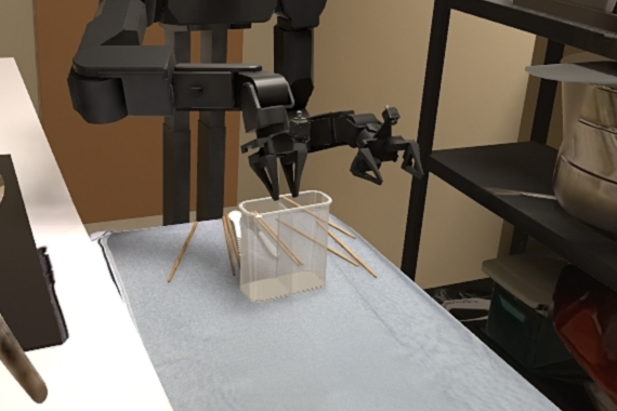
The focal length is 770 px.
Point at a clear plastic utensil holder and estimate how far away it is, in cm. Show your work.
Position in the image: (270, 267)
Opposite edges: (285, 194), (287, 296)
Apparent size = √((287 − 285)² + (296 − 194)²) = 102 px
True size ≈ 17.1 cm
Depth = focal length × true size ÷ apparent size = 770 × 17.1 ÷ 102 = 129.1 cm
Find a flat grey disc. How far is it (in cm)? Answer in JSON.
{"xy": [615, 76], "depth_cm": 132.9}
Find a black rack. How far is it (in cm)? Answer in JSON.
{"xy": [513, 169], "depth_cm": 181.2}
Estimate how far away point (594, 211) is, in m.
1.463
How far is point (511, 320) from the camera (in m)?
1.765
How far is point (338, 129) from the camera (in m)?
1.728
